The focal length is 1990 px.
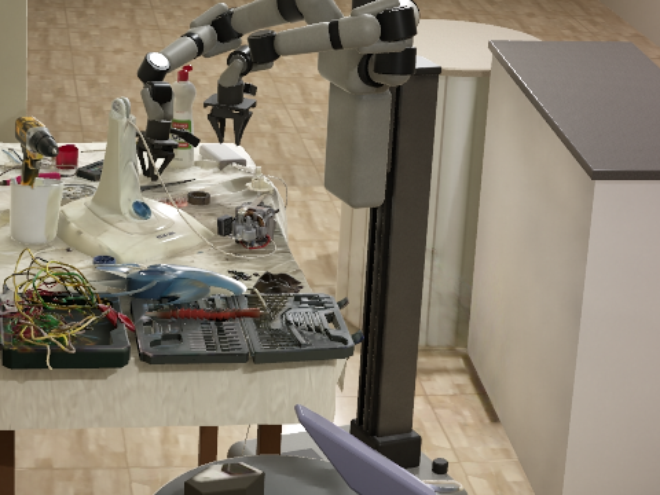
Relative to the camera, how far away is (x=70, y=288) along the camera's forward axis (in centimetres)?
405.1

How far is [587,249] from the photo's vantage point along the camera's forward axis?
4.81m

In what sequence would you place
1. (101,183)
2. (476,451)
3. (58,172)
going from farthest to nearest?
(476,451) > (58,172) > (101,183)

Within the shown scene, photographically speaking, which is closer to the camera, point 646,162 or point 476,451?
point 646,162

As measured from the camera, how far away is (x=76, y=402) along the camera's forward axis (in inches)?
147.24

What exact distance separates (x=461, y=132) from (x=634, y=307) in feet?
4.24

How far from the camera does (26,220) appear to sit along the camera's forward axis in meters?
4.25

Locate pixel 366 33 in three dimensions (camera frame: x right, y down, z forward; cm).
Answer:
(7.7, -44.9, 418.5)

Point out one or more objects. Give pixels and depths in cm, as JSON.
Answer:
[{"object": "yellow cordless drill", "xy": [29, 128], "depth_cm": 437.0}, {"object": "white cylinder", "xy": [37, 211], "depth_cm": 424.0}, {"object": "tangled wires", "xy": [32, 334], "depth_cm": 365.3}, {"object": "blue fan blade", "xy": [153, 283], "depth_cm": 392.1}, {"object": "red ribbed rod", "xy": [233, 315], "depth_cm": 388.1}]

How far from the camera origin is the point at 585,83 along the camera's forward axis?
5494mm

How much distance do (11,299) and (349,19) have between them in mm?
946

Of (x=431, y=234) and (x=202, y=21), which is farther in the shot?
(x=431, y=234)

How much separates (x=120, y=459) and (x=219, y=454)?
0.894ft

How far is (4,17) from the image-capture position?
568.0 centimetres

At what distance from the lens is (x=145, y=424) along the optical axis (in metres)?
3.78

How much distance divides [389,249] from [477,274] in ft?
4.38

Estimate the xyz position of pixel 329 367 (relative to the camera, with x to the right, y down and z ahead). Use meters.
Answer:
(-0.001, 0.230, 3.811)

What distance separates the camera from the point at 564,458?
16.449 ft
